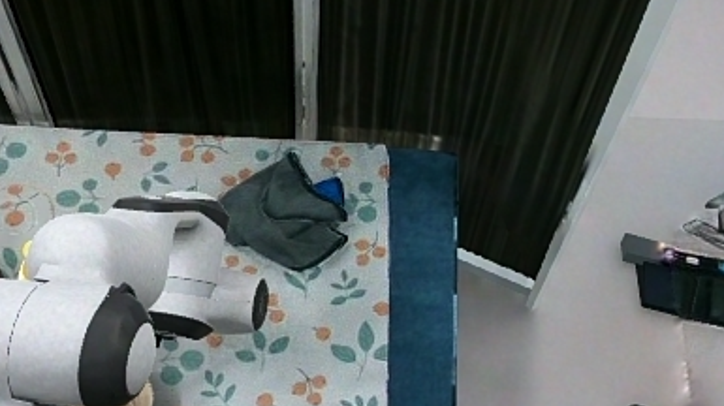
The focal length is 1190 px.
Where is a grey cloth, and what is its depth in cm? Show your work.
Pixel: (298, 209)
Edges: (237, 184), (343, 244)
Size in the image = sqrt((343 - 237)^2 + (244 - 184)^2) = 122 px
True size ≈ 20.1 cm
Depth = focal length * true size / size in the image = 1190 * 20.1 / 122 = 196.1 cm
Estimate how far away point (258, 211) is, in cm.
190.8
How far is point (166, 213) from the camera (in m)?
1.336
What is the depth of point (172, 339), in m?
1.644
